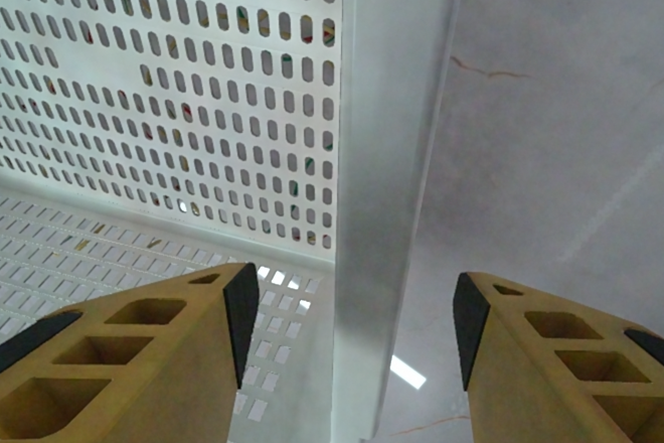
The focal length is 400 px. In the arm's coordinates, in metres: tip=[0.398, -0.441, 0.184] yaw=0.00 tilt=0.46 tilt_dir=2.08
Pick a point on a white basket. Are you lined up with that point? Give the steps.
White basket: pixel (311, 423)
Where the gripper would land: (422, 185)
Error right in the picture ≈ -0.033 m
Error up in the picture ≈ -0.094 m
Picture right, in the arm's axes = (cos(yaw), sin(yaw)) = (cos(0.00), sin(0.00)) = (1.000, 0.000)
Picture up, in the arm's axes = (-sin(yaw), cos(yaw)) = (0.000, 1.000)
Move = error right × picture right + error up × picture up = -0.033 × (1.000, 0.000) + (-0.094) × (0.000, 1.000) = (-0.033, -0.094) m
New position = tip + move = (0.398, -0.441) + (-0.033, -0.094) = (0.365, -0.535) m
Distance to move = √((-0.033)² + (-0.094)²) = 0.100 m
Lined up (within 0.02 m)? 0.100 ≥ 0.02, so no
